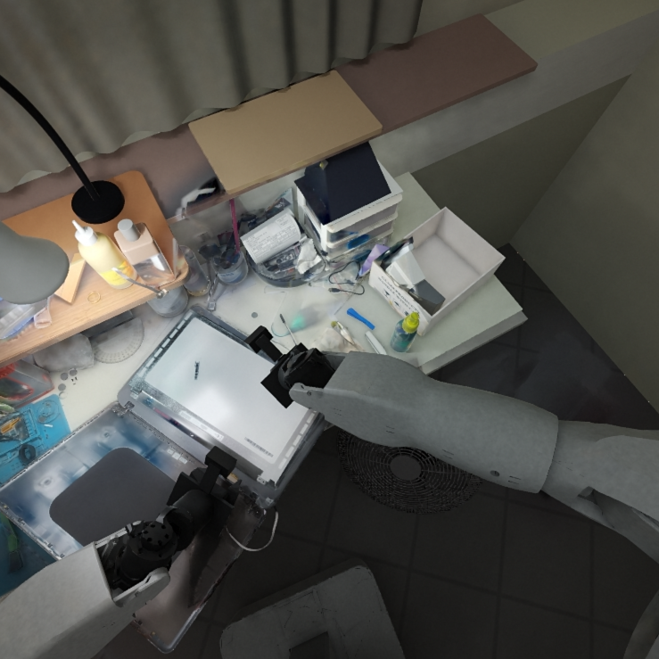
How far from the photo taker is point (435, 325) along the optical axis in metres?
0.888

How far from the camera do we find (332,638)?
1191 millimetres

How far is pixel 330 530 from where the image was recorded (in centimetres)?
151.6

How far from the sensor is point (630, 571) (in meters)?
1.483

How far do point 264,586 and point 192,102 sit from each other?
1.520 metres

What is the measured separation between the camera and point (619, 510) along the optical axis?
42.6 centimetres

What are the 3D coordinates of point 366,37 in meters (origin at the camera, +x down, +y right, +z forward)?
(-0.612, 0.078, 0.849)

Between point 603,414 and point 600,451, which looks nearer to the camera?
point 600,451

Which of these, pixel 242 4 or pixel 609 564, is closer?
pixel 242 4

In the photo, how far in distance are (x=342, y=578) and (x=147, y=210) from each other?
1.182 meters

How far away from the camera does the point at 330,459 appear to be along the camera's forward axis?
161.6 centimetres

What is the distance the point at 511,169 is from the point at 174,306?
1.177 m

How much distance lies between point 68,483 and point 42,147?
58.2cm

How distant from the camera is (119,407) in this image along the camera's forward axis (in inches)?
31.28

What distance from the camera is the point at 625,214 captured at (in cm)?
145.5

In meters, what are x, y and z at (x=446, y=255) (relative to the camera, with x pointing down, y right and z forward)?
(-0.175, 0.276, 0.956)

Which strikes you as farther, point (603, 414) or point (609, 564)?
point (603, 414)
